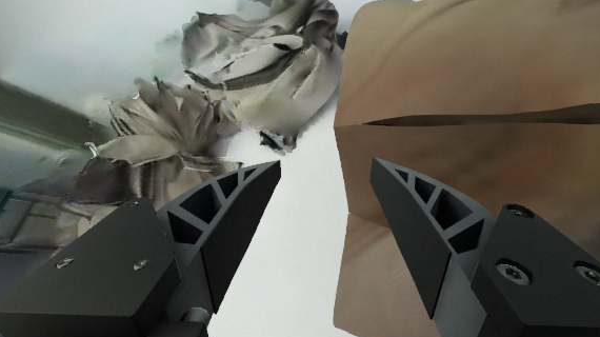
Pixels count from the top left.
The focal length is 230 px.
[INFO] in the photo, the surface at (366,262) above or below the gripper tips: below
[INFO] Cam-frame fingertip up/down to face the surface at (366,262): down
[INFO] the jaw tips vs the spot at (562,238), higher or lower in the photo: higher
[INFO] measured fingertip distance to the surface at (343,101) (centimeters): 14
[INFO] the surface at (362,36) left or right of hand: right
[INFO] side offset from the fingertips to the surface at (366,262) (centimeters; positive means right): +4
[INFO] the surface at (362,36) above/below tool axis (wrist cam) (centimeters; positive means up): +7
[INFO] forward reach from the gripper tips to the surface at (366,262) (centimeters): 6
